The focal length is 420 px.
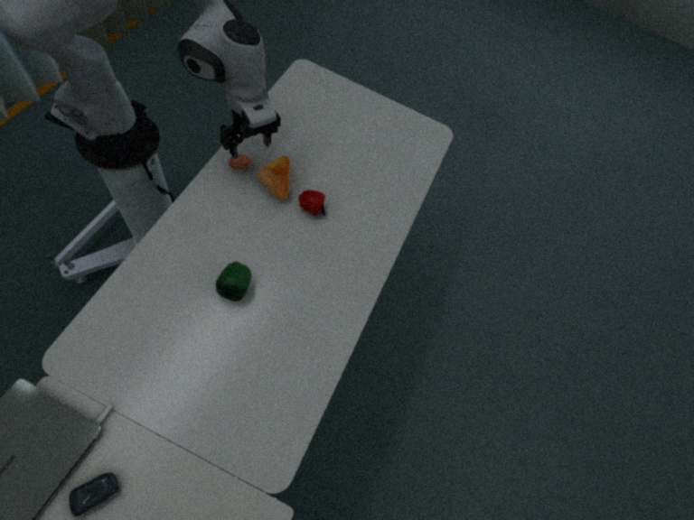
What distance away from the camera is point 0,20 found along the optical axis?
85.4cm

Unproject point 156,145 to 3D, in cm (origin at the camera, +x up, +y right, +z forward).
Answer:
(35.6, -59.2, 131.6)

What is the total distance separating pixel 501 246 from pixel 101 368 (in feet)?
6.447

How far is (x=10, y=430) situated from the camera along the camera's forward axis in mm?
826

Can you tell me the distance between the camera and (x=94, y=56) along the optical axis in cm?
101.8

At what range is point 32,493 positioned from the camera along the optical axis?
78.8 centimetres

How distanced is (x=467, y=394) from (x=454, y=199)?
3.470 ft

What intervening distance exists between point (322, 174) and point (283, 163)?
0.128 metres

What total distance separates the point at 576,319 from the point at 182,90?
2.471 metres

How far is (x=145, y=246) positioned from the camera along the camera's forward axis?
3.479ft

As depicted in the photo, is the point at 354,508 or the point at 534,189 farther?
the point at 534,189

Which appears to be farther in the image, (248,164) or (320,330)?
(248,164)

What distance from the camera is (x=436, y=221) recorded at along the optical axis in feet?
7.507

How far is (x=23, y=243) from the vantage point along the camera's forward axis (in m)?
1.861

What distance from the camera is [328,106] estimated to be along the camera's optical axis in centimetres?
137.7

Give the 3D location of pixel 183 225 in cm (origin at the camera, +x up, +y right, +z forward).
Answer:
(9.1, -42.6, 110.3)

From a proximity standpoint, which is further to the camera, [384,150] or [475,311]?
[475,311]
